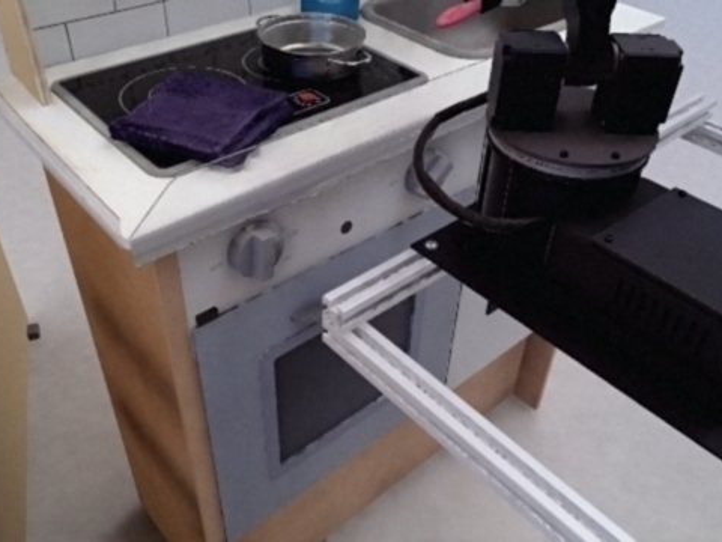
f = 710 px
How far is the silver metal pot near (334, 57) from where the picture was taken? Around 24.2 inches.
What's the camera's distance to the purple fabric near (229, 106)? It's about 22.3 inches away.
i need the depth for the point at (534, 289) It's about 16.8 inches away.
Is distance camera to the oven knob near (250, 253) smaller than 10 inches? no
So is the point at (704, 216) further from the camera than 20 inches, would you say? no
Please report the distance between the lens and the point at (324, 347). The point at (324, 347) sits about 27.1 inches away.
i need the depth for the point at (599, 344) Depth: 16.0 inches.
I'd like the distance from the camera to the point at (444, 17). About 29.3 inches.
